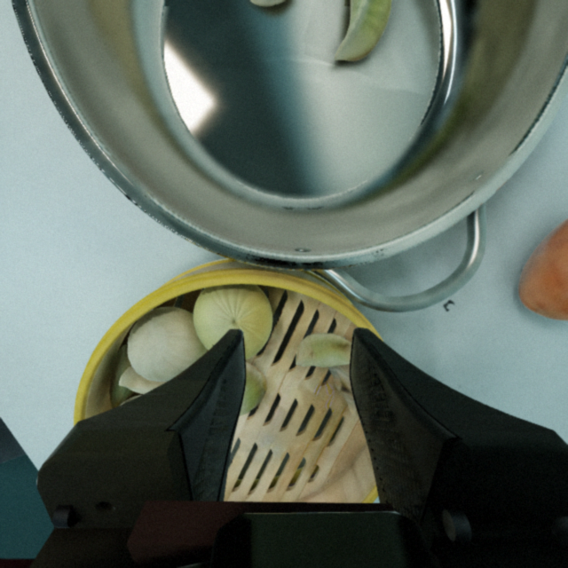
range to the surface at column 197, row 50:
20.1 centimeters
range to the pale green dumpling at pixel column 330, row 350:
21.1 centimeters
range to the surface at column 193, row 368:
8.6 centimeters
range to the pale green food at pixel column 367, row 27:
18.7 centimeters
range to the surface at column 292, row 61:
20.5 centimeters
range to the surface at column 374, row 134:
21.8 centimeters
